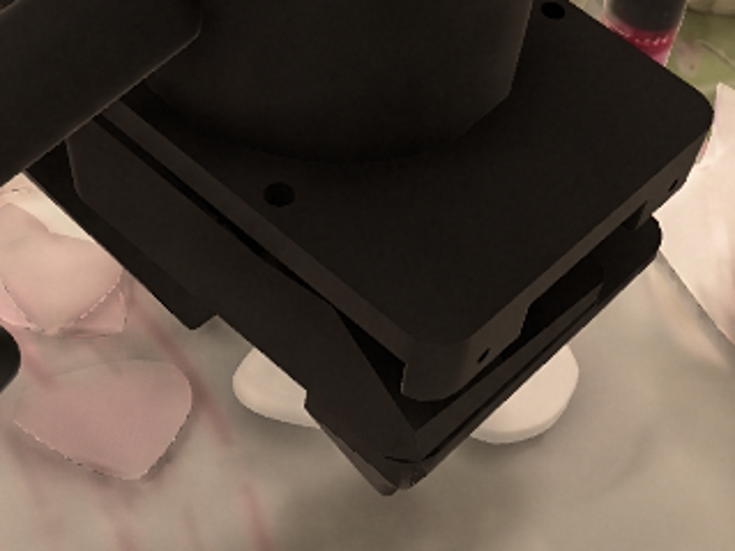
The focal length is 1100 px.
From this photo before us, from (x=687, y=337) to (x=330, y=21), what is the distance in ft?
0.54

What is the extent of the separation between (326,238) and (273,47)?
0.02 m

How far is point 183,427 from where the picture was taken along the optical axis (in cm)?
24.0

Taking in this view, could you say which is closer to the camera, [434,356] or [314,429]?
[434,356]

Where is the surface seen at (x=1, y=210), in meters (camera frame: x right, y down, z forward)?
(-0.083, -0.014, 0.270)

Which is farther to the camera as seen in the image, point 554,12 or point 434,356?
point 554,12

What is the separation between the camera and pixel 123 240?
21.4 centimetres

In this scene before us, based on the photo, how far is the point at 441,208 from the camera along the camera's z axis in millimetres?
144

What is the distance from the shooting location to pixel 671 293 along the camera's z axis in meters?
0.27

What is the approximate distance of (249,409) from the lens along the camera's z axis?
243 millimetres

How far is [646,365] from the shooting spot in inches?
10.13

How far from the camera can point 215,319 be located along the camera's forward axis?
0.26 meters

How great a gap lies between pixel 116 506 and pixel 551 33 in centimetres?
12.9

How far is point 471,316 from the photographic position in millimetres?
134

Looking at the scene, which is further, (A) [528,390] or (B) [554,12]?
(A) [528,390]

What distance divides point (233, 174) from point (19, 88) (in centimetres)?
2.9

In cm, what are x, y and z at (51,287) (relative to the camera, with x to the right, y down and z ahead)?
(-6.8, 0.3, 25.6)

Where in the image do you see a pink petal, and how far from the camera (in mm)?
(95, 420), 237 mm
